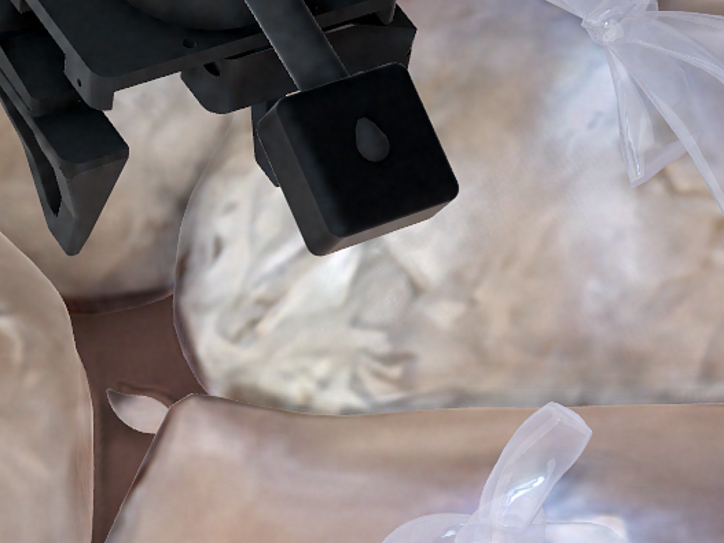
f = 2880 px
> So how far away from us is the garlic clove located at (139, 417) in this picture? Report lengths in millimetres. Answer in JSON.
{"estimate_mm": 970}
> distance camera the point at (117, 121)
Report lengths in millimetres. Answer in JSON.
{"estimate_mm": 1007}
> camera to the point at (568, 510) distance pls
Report lengths in millimetres. Answer in JSON.
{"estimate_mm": 821}
> Which of these is closer to the viewer: the point at (570, 503) or the point at (463, 292)? Answer in JSON.
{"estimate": "point at (570, 503)"}
> Depth to the point at (493, 424), please. Report lengths in millimetres. Answer in JSON.
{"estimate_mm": 895}
